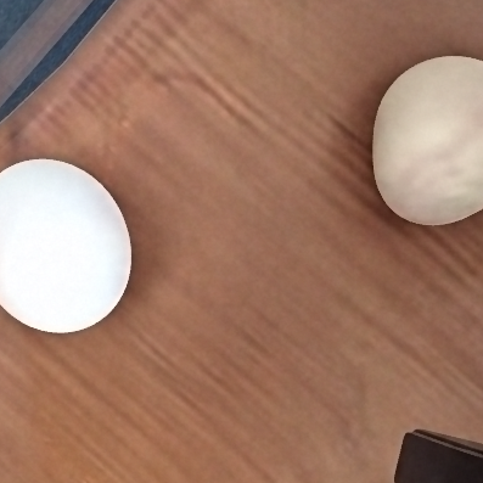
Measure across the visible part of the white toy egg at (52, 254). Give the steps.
True span ≈ 4.8 cm
Edges: (52, 159), (52, 332)
Span in pixels = 332 - 159 = 173 px
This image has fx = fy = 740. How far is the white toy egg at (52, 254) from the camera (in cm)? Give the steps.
Distance = focal length × true span / span in pixels = 740 × 4.8 / 173 = 20.5 cm
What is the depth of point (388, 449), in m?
0.230
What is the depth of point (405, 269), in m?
0.233
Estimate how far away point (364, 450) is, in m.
0.230
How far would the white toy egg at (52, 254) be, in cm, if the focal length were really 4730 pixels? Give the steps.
Distance = focal length × true span / span in pixels = 4730 × 4.8 / 173 = 131.2 cm
